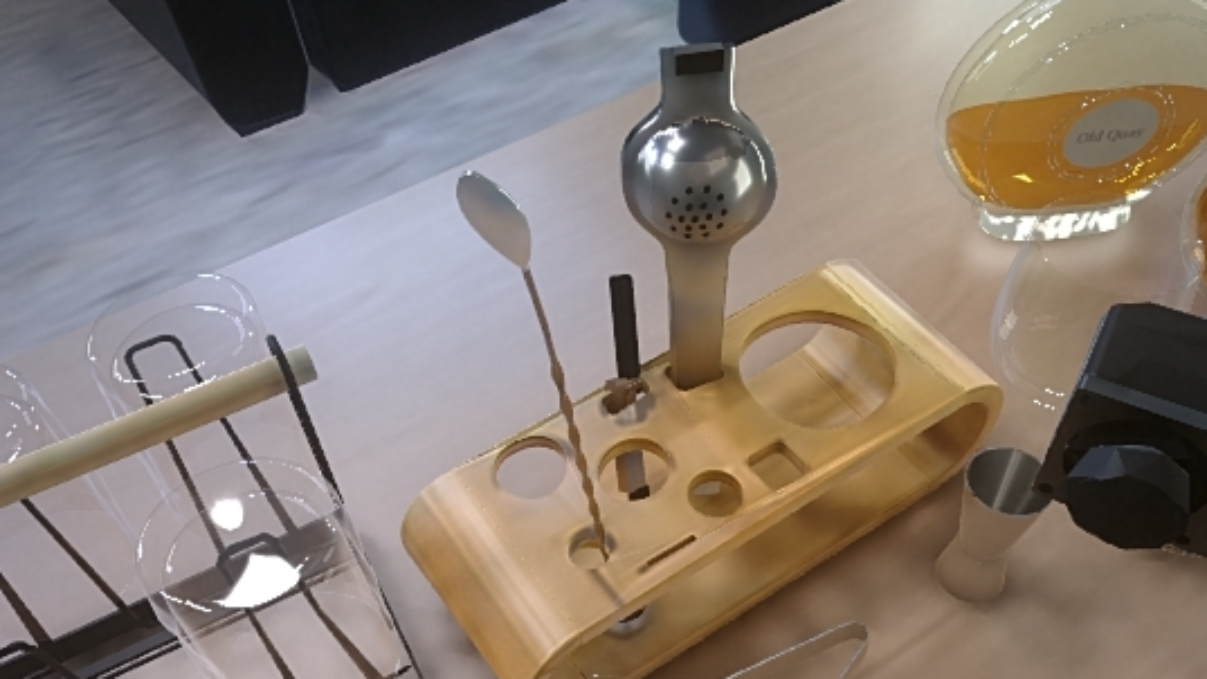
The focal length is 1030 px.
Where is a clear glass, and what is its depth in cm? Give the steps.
Location: (252, 617)
Edges: (184, 650), (362, 548)
Span in pixels = sqrt((362 - 184)^2 + (650 - 548)^2) = 205 px
Actual span ≈ 6.2 cm
Distance = focal length * actual span / span in pixels = 1030 * 6.2 / 205 = 31.2 cm
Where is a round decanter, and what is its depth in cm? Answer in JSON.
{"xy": [1154, 34], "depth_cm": 54.1}
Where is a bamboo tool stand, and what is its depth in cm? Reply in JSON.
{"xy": [491, 547], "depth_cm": 42.8}
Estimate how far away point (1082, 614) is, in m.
0.480
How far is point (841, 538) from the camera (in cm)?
49.9
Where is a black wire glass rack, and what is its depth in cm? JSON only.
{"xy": [212, 399], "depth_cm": 34.5}
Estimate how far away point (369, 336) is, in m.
0.614
